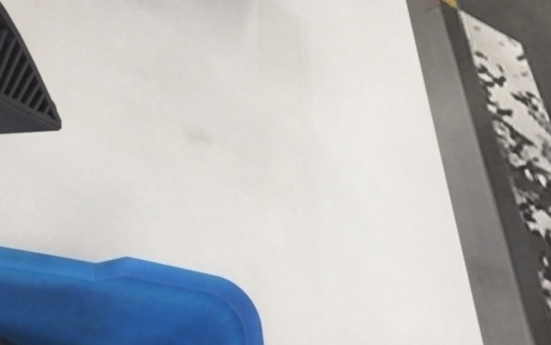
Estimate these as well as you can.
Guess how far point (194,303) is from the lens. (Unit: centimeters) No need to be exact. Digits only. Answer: 31
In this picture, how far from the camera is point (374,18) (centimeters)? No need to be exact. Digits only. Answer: 75
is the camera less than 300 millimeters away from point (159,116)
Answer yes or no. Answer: no
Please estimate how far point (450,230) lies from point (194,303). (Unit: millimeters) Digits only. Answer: 340
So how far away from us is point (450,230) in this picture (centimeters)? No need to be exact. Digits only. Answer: 58
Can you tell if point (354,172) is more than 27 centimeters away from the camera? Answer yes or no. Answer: yes
